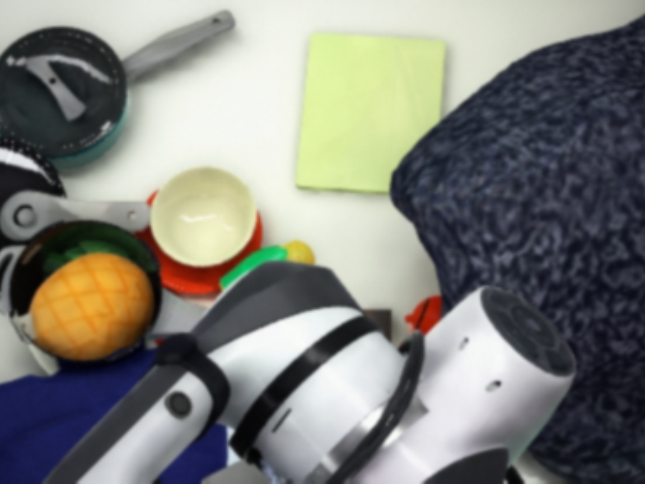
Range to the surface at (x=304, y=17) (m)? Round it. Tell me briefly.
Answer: Depth: 1.8 meters.
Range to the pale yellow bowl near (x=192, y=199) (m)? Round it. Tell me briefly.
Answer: Depth: 1.7 meters.
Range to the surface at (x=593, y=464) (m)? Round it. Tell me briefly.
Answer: Depth: 1.6 meters.
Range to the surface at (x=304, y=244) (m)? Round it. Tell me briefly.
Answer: Depth: 1.7 meters.
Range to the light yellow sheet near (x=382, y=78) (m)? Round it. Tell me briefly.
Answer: Depth: 1.7 meters.
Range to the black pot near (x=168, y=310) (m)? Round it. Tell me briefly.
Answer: Depth: 1.6 meters.
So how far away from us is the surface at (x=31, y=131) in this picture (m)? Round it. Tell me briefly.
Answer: That's 1.7 meters.
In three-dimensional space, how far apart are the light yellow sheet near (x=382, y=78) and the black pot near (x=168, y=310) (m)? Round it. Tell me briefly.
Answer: Roughly 0.3 meters.
